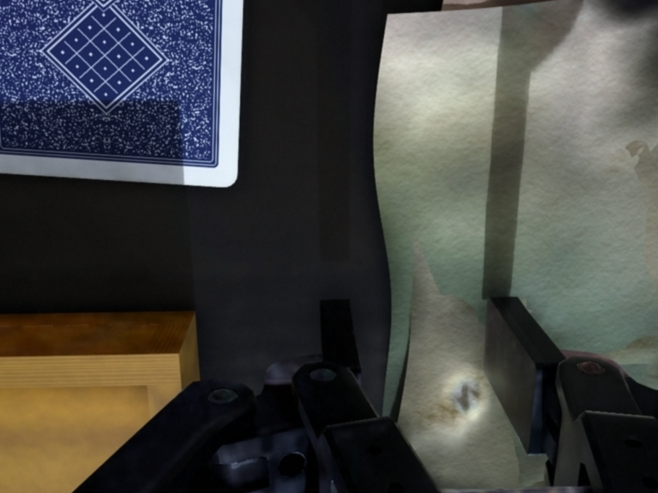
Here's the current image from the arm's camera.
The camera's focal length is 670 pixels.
The distance from the camera to the wooden tray wall at (67, 352) is 0.155 m.
The distance from the camera to pixel (582, 108) comes out to 0.162 m.
The estimated distance from the wooden tray wall at (67, 352) to pixel (296, 74) is 0.084 m.
From the viewpoint of this photo, pixel (110, 103) is 0.159 m away.
The depth at pixel (296, 74) is 0.161 m.
The distance between the lens and pixel (324, 70) is 0.161 m.
The depth at pixel (253, 347) is 0.182 m.
